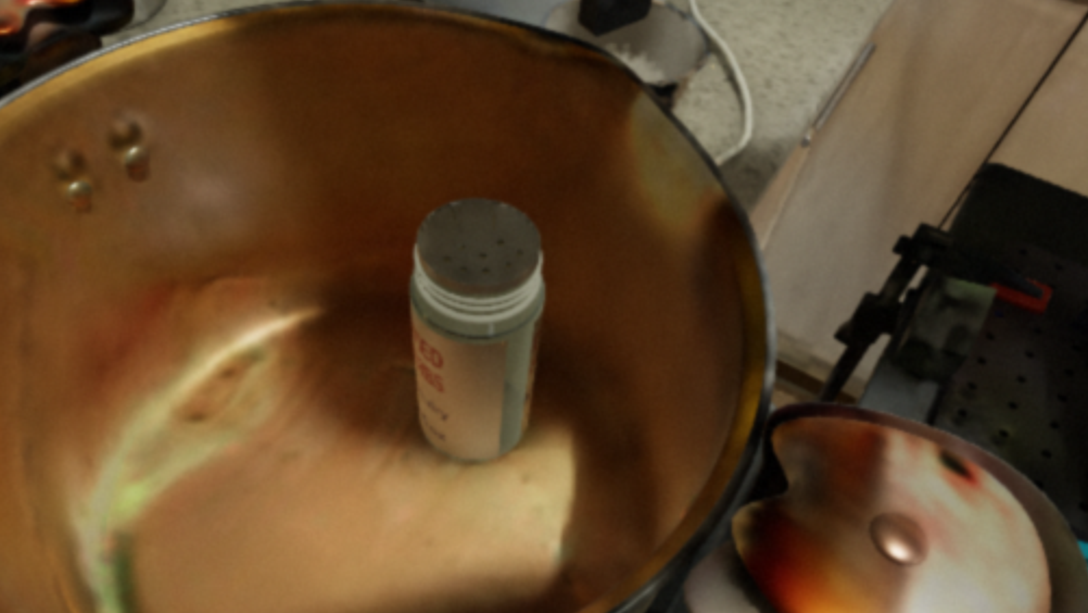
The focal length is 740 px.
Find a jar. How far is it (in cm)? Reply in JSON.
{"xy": [502, 340], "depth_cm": 24.4}
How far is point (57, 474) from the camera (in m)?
0.253
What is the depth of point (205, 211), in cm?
28.3
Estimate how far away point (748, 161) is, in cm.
52.6
